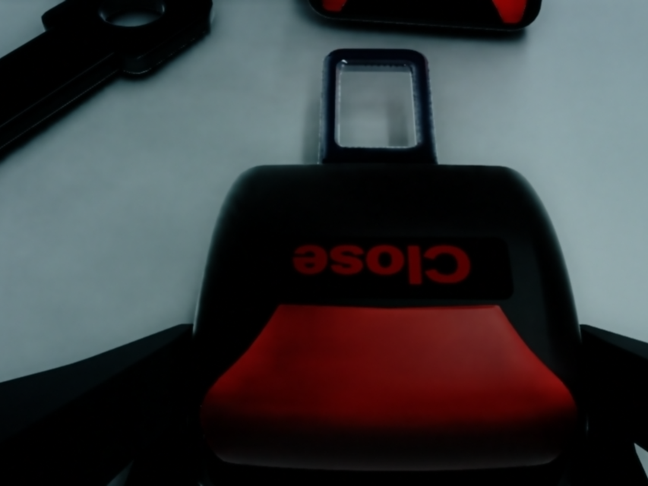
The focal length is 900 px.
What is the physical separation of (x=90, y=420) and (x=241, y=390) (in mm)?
31

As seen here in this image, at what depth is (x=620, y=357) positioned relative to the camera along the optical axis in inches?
3.97

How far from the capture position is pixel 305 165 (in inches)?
5.27

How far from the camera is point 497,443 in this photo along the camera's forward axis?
0.358 feet

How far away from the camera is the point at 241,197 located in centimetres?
12.5

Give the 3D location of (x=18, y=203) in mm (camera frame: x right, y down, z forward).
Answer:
(-55, -7, 165)

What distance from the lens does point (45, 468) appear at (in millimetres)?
68

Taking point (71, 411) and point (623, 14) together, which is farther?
point (623, 14)

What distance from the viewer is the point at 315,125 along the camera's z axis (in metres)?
0.179

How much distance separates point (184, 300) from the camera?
0.491 feet

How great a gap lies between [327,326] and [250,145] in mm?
74

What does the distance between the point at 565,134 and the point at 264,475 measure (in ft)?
0.305

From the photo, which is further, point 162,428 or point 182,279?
point 182,279

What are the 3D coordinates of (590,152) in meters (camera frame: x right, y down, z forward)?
(0.051, -0.017, 0.172)

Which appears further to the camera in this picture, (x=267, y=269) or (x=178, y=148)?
(x=178, y=148)

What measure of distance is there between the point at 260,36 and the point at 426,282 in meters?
0.105

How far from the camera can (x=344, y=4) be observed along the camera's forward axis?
19.7 centimetres
